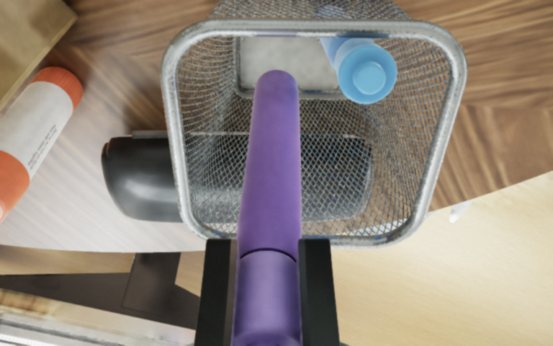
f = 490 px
Operator: From the fingertips, how far forward (along the gripper axis) is the purple marker at (x=267, y=227), in millimeters?
Robot: 8mm
Operator: Verify: TCP axis passes within 9mm of the mesh bin at (x=284, y=32).
(A) No (B) Yes
Robot: A
Operator: tcp to the mesh bin at (x=284, y=32) along the approach axis, how far
(A) 251mm (B) 471mm (C) 71mm (D) 134mm
Robot: C
